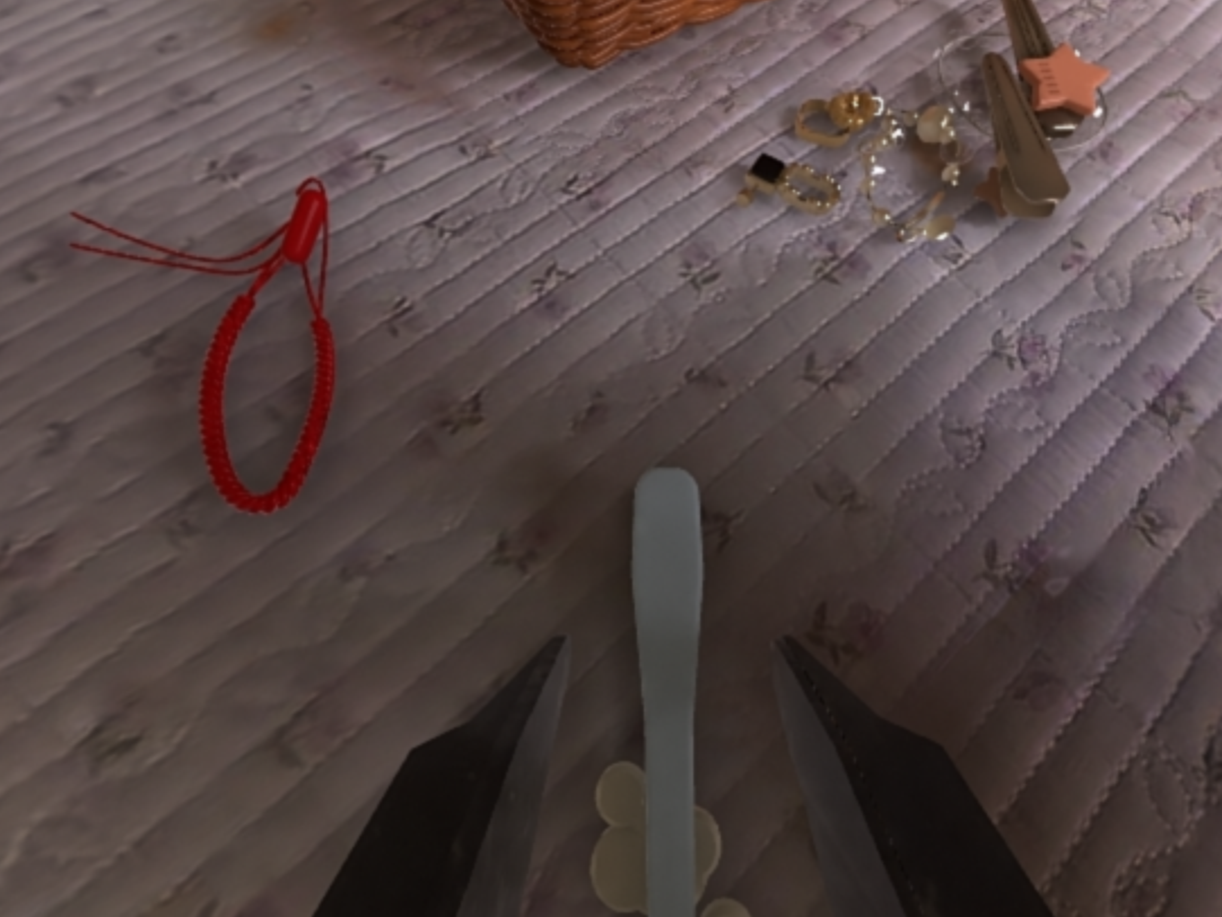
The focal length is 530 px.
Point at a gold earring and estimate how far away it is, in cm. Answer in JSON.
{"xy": [854, 100], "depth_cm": 16.7}
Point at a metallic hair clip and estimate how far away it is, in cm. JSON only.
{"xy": [1028, 172], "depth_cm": 14.3}
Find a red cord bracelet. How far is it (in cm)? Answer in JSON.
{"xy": [211, 396], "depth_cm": 11.9}
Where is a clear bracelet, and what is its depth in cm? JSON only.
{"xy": [938, 84], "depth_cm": 17.1}
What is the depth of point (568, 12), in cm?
15.0
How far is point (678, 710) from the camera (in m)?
0.094
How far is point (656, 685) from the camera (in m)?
0.095
